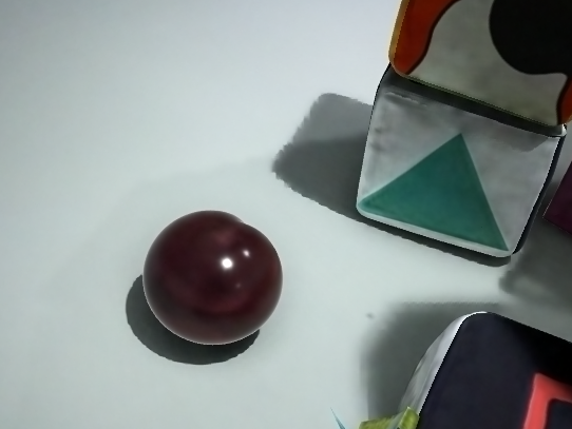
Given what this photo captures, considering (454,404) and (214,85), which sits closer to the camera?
(454,404)

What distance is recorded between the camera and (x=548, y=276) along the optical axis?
38.5cm

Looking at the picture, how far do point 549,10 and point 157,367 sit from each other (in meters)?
0.195

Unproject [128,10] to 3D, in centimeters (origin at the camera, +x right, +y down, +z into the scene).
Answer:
(-9.4, -12.2, 49.0)

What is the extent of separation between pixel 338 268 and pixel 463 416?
0.149 m

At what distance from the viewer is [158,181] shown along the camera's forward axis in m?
0.388

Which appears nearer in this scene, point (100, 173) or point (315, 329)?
point (315, 329)

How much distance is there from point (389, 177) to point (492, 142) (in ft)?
0.160

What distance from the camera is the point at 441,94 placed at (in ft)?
1.121

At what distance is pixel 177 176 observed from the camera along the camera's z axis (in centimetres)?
39.3

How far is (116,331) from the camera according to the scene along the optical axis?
12.72 inches

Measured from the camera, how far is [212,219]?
0.312 meters

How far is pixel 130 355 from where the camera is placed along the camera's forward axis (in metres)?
0.316

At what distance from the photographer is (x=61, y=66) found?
44.0 cm

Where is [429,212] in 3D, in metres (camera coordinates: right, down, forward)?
(0.064, -0.001, 0.372)

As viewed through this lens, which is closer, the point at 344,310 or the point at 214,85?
the point at 344,310

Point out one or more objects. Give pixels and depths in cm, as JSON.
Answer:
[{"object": "dark red plum", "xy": [186, 262], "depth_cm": 29.9}]

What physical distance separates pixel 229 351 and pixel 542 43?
0.546 feet
